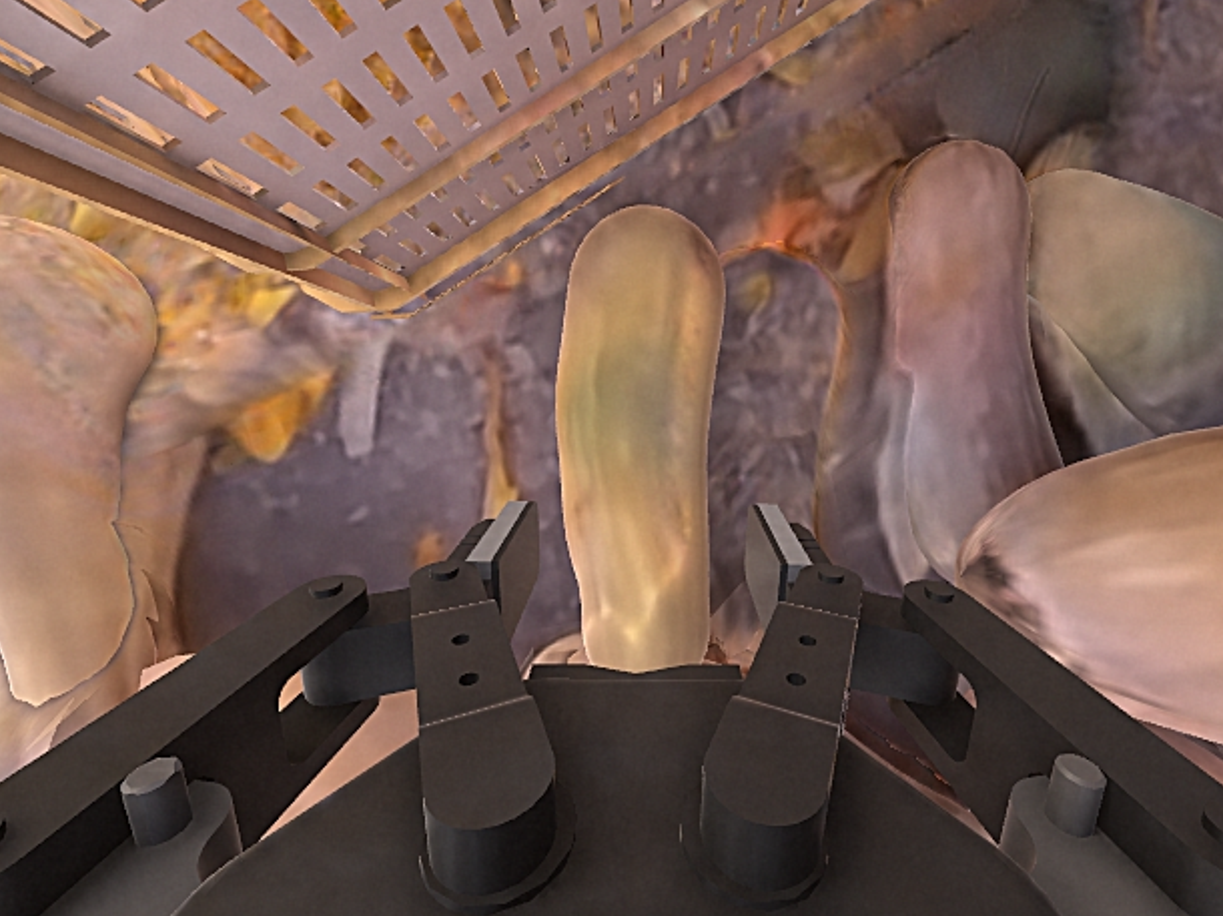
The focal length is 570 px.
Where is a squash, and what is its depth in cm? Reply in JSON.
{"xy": [628, 478], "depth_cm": 28.3}
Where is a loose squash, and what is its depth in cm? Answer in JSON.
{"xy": [975, 305], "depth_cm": 31.1}
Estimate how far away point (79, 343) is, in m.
0.287
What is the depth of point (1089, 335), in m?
0.314
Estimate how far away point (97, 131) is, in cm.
15.3
